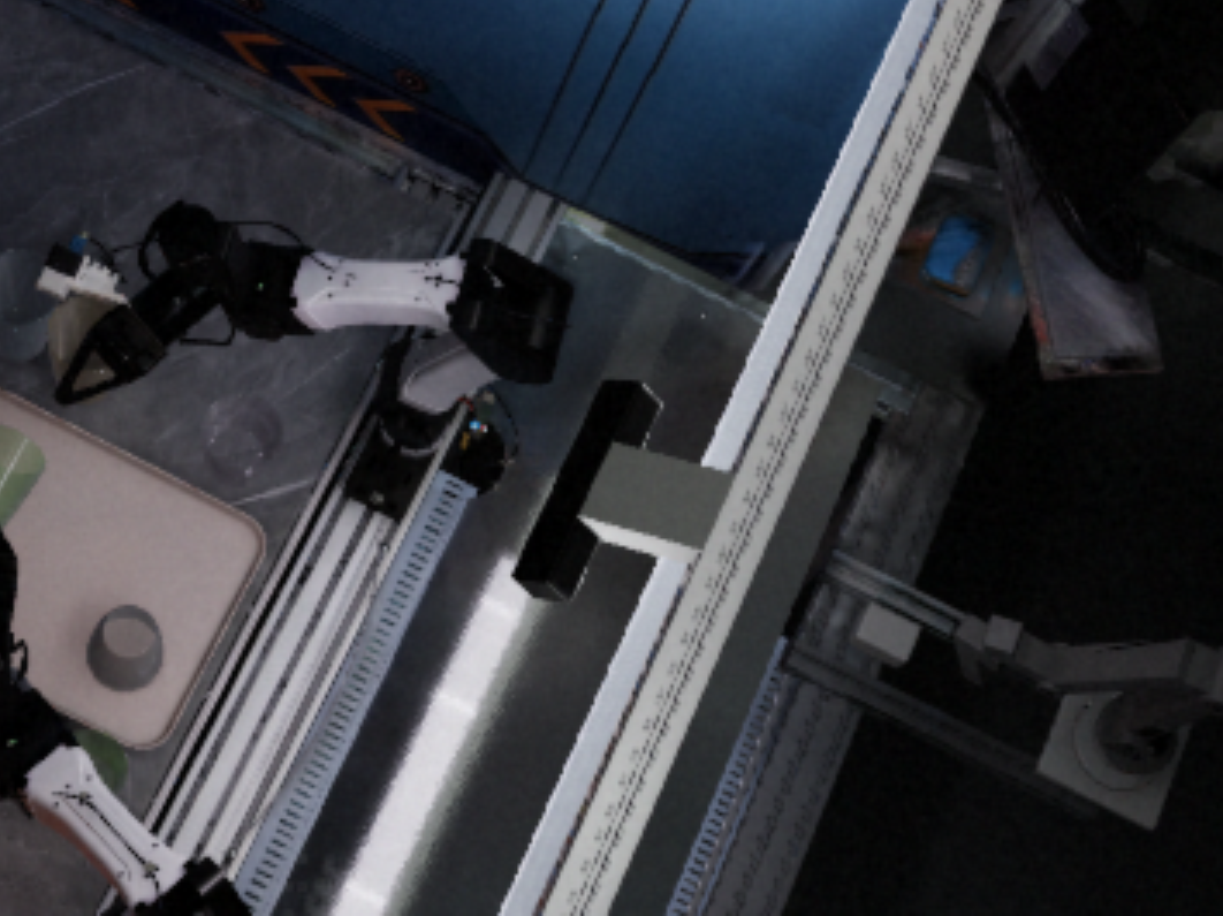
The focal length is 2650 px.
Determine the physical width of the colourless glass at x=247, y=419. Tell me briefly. Looks like 0.3 ft.
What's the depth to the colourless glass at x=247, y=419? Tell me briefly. It's about 9.0 ft away.
